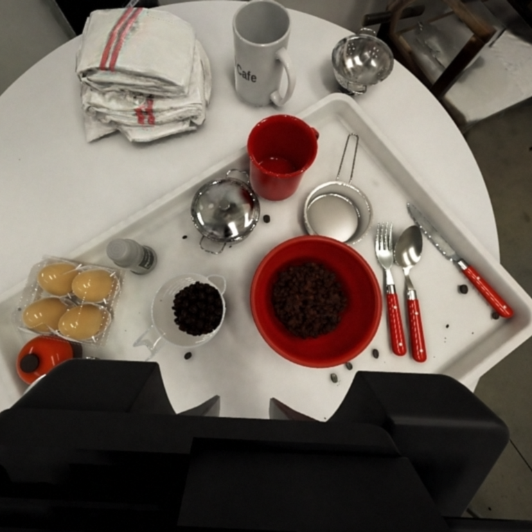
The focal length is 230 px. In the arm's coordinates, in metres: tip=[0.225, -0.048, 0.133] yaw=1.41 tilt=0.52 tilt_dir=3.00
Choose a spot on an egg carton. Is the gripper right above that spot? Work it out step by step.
Egg carton: at (68, 314)
Spot straight below the gripper: (245, 347)
Offset right in the picture ~ -0.209 m
Offset up in the picture ~ 0.040 m
Picture right, in the arm's axes = (cos(yaw), sin(yaw)) = (cos(1.41), sin(1.41)) = (0.160, 0.987)
Picture up, in the arm's axes = (-sin(yaw), cos(yaw)) = (-0.987, 0.160)
Move = offset right * picture right + offset up * picture up = -0.209 * (0.160, 0.987) + 0.040 * (-0.987, 0.160) = (-0.073, -0.200) m
Target = tip + move = (0.225, -0.048) + (-0.073, -0.200) = (0.152, -0.248) m
Distance to move = sqrt((-0.073)**2 + (-0.200)**2) = 0.213 m
Lined up (within 0.02 m)? 0.213 >= 0.02, so no
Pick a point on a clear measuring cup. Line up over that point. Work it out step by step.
Clear measuring cup: at (158, 333)
Spot straight below the gripper: (245, 347)
Offset right in the picture ~ -0.095 m
Offset up in the picture ~ 0.025 m
Picture right, in the arm's axes = (cos(yaw), sin(yaw)) = (cos(1.41), sin(1.41)) = (0.160, 0.987)
Picture up, in the arm's axes = (-sin(yaw), cos(yaw)) = (-0.987, 0.160)
Move = offset right * picture right + offset up * picture up = -0.095 * (0.160, 0.987) + 0.025 * (-0.987, 0.160) = (-0.040, -0.090) m
Target = tip + move = (0.225, -0.048) + (-0.040, -0.090) = (0.185, -0.138) m
Distance to move = sqrt((-0.040)**2 + (-0.090)**2) = 0.098 m
Already lined up (within 0.02 m)? 0.098 >= 0.02, so no
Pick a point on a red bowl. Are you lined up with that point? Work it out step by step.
Red bowl: at (351, 280)
Spot straight below the gripper: (245, 347)
Offset right in the picture ~ 0.143 m
Offset up in the picture ~ 0.100 m
Picture right, in the arm's axes = (cos(yaw), sin(yaw)) = (cos(1.41), sin(1.41)) = (0.160, 0.987)
Picture up, in the arm's axes = (-sin(yaw), cos(yaw)) = (-0.987, 0.160)
Move = offset right * picture right + offset up * picture up = 0.143 * (0.160, 0.987) + 0.100 * (-0.987, 0.160) = (-0.076, 0.157) m
Target = tip + move = (0.225, -0.048) + (-0.076, 0.157) = (0.149, 0.109) m
Distance to move = sqrt((-0.076)**2 + 0.157**2) = 0.174 m
Lined up (within 0.02 m)? 0.174 >= 0.02, so no
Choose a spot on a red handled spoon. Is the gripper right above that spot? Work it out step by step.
Red handled spoon: at (405, 249)
Spot straight below the gripper: (245, 347)
Offset right in the picture ~ 0.236 m
Offset up in the picture ~ 0.154 m
Picture right, in the arm's axes = (cos(yaw), sin(yaw)) = (cos(1.41), sin(1.41)) = (0.160, 0.987)
Picture up, in the arm's axes = (-sin(yaw), cos(yaw)) = (-0.987, 0.160)
Move = offset right * picture right + offset up * picture up = 0.236 * (0.160, 0.987) + 0.154 * (-0.987, 0.160) = (-0.114, 0.258) m
Target = tip + move = (0.225, -0.048) + (-0.114, 0.258) = (0.111, 0.210) m
Distance to move = sqrt((-0.114)**2 + 0.258**2) = 0.282 m
Lined up (within 0.02 m)? 0.282 >= 0.02, so no
